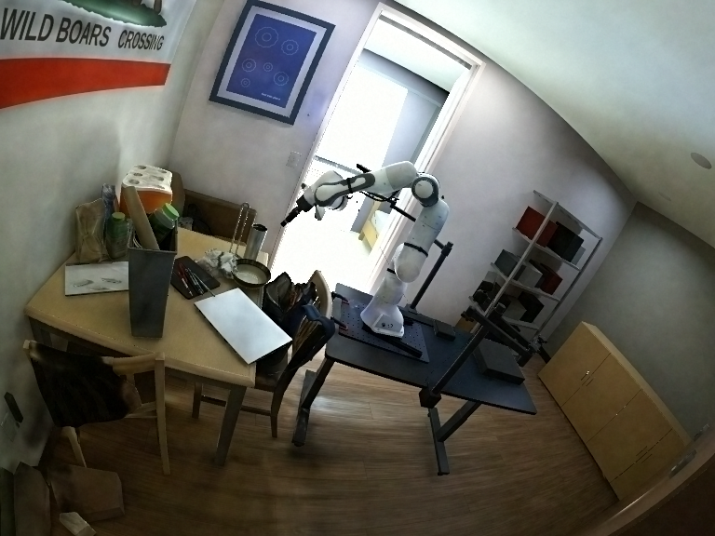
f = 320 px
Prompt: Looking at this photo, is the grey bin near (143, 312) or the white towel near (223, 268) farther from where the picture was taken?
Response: white towel

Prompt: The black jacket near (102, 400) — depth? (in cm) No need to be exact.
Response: 72

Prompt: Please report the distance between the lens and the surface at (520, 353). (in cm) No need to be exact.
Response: 83

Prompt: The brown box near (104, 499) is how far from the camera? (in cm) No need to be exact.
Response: 77

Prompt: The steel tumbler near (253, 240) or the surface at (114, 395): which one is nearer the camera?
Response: surface at (114, 395)

